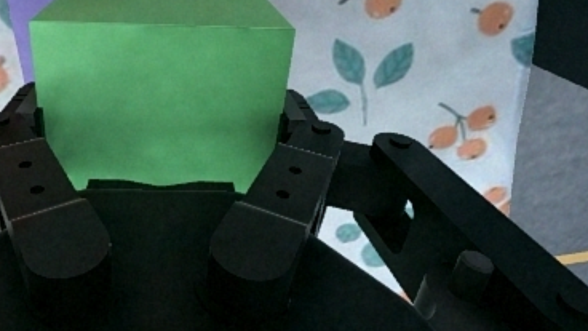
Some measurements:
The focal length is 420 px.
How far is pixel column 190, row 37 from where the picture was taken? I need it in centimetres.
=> 10.3
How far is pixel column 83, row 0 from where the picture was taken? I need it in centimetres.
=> 11.2
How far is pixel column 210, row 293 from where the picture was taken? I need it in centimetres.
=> 6.5
